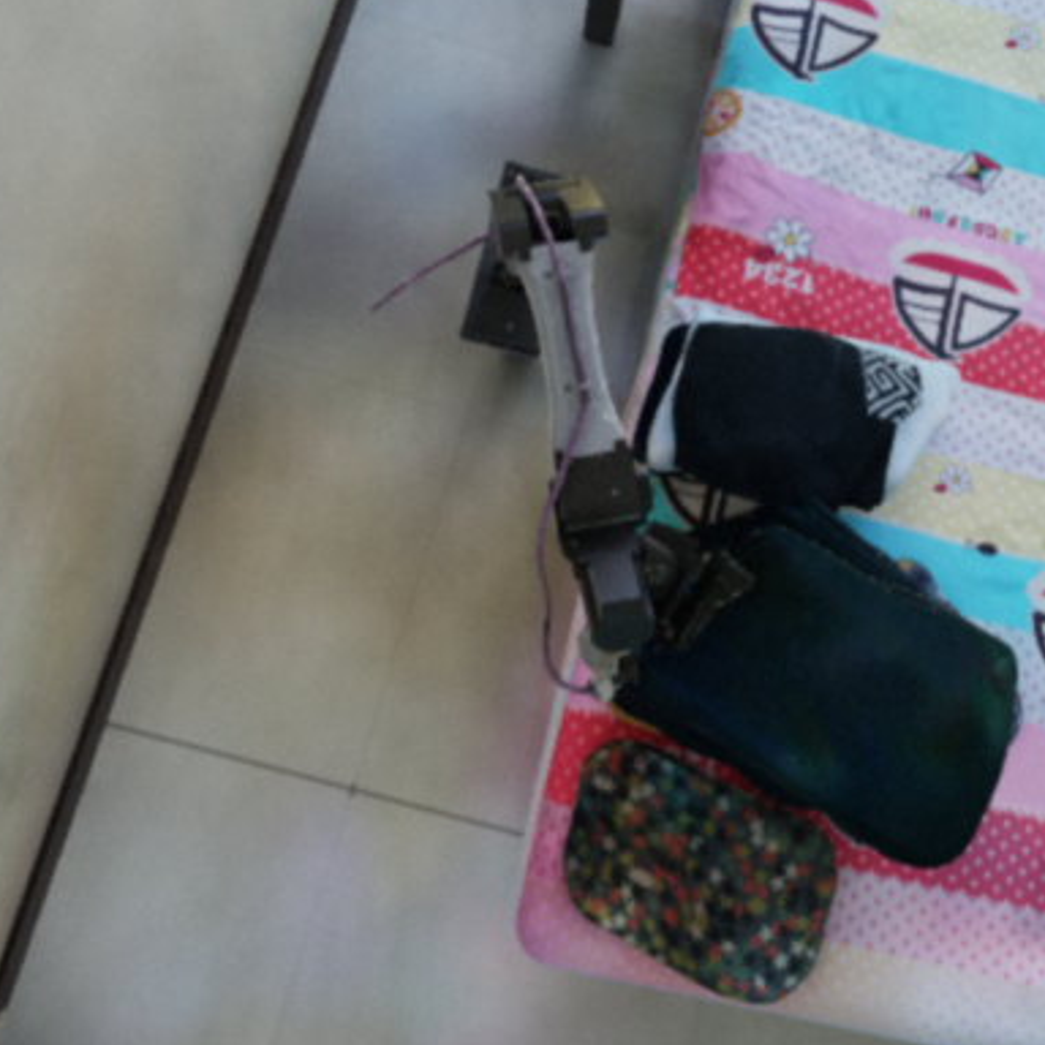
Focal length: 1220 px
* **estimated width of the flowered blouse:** 0.7 feet
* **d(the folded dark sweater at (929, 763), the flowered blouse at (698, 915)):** 1.1 feet
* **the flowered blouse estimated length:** 1.0 feet
